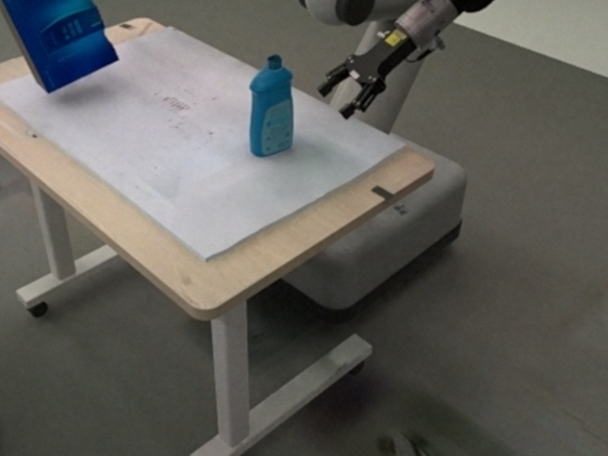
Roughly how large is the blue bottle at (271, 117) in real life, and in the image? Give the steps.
Real size ≈ 19.2 cm
Edges: (271, 55), (271, 155)
Apparent size = 155 − 55 = 100 px
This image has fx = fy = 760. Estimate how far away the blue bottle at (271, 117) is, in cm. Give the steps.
Distance = focal length × real size ÷ apparent size = 760 × 19.2 ÷ 100 = 145.9 cm
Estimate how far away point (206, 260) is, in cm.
121.3
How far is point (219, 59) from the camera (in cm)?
179.2
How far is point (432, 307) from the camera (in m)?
2.05
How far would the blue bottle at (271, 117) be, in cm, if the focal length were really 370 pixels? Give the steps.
Distance = focal length × real size ÷ apparent size = 370 × 19.2 ÷ 100 = 71.0 cm
